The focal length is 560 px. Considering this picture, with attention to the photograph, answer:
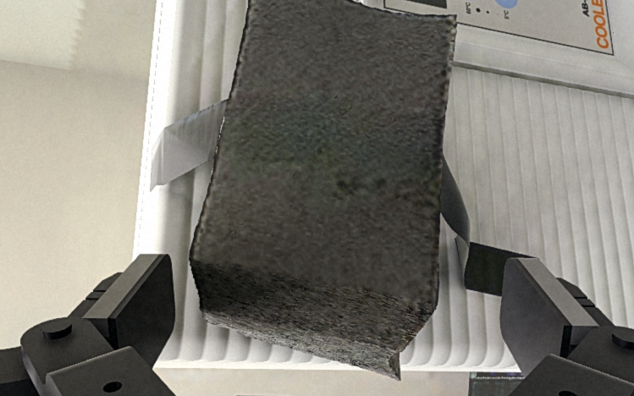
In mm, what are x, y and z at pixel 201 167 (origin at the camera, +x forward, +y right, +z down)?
(205, -42, -11)

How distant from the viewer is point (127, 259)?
105.9 centimetres

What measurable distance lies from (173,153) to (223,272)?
0.062m

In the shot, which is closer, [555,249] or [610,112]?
[555,249]

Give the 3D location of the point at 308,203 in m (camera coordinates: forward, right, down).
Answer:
(0.141, -0.002, 0.001)

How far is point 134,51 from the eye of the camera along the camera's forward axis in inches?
36.76

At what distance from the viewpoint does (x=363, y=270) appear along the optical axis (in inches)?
5.37

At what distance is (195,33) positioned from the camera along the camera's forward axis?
218 millimetres

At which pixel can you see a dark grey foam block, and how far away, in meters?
[307, 155], 0.146 meters

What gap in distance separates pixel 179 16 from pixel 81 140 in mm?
930

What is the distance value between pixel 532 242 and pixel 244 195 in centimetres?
14.7

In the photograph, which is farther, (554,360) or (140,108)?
(140,108)

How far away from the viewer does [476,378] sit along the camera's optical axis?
32.36 inches

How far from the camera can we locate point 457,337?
0.217 metres

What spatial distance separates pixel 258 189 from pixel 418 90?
52mm

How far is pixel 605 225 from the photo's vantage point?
0.251 m

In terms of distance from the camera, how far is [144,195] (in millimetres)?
229

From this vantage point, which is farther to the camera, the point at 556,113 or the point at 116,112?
the point at 116,112
